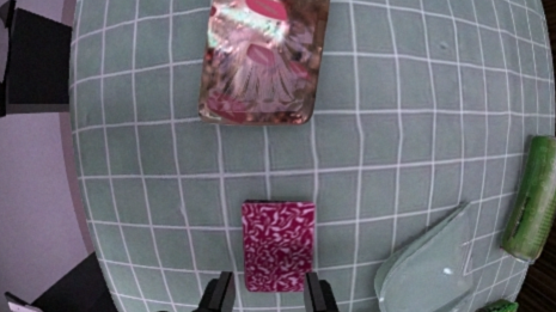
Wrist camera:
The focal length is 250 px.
Q1. Say how the jaws should travel, in their own frame, to arrive at the brown patterned box located at x=266, y=62. Round it.
A1. 0 centimeters left, 14 centimeters up, 4 centimeters forward.

Q2. Left or right of the claw is the light green dustpan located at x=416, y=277?
A2. Right.

Q3. Please give the three-axis offset from the jaws to the green drink can. Round it.
A3. 29 centimeters right, 4 centimeters up, 3 centimeters forward.

Q4. Robot, how far up or down in your own frame do you need to shift to line up with point x=307, y=6? Round it.
A4. 18 centimeters up.

Q5. how far sideways is point x=208, y=65 from the tool tip
Round it.
A5. 4 centimeters left.

